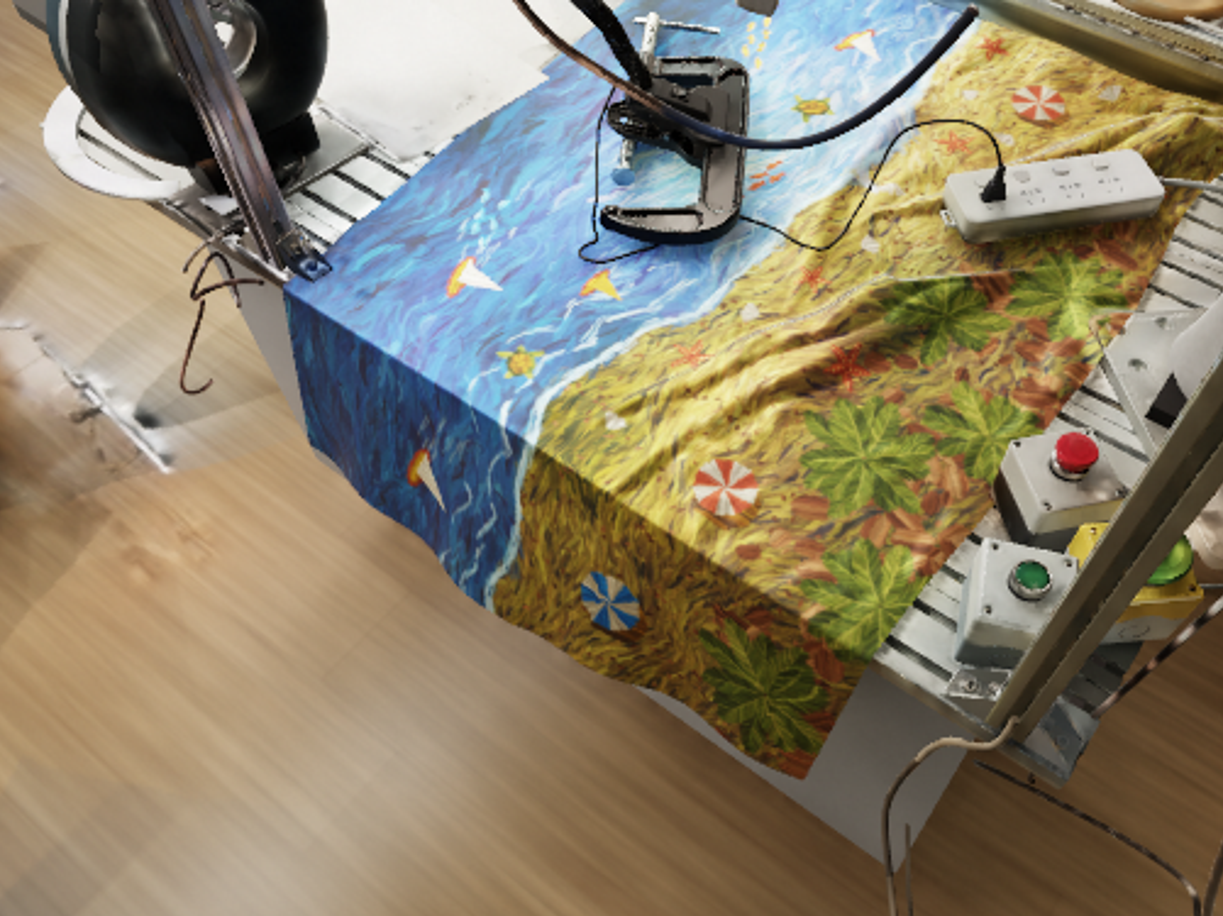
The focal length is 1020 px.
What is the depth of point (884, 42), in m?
1.212
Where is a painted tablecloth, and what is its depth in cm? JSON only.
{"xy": [562, 450], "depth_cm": 86.8}
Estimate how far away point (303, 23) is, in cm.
99.1
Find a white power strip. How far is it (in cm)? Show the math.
Location: (1041, 184)
Edges: (939, 212), (1164, 180)
Apparent size = √((1164 - 939)² + (212 - 180)²) = 227 px
Actual size ≈ 22.6 cm
Depth = focal length × actual size / apparent size = 1020 × 22.6 / 227 = 101.6 cm
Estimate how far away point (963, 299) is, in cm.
96.1
